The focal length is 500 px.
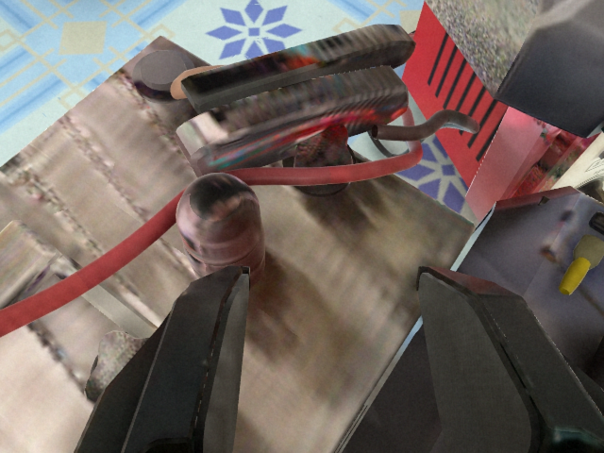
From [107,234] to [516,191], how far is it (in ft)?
0.87

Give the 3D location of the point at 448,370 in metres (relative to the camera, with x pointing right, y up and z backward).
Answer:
(0.025, -0.024, -0.086)

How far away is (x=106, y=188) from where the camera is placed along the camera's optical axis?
15.9 cm

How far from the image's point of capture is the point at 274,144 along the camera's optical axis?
5.82 inches

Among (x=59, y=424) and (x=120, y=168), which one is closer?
(x=59, y=424)

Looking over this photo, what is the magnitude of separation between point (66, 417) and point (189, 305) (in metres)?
0.08

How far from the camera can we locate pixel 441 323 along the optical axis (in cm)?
9.0

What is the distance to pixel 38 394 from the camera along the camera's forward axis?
132 mm

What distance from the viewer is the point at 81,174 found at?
0.16 metres

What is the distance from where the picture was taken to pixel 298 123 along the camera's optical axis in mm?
145

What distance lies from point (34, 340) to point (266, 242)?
70 millimetres

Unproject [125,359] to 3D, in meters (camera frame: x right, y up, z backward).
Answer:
(-0.044, -0.033, -0.125)

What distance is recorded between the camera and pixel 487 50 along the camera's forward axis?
23.7cm

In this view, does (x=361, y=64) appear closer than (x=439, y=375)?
No

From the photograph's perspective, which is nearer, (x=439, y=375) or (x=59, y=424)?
(x=439, y=375)

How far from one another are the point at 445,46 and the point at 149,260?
0.28 meters

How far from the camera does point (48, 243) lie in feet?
0.46
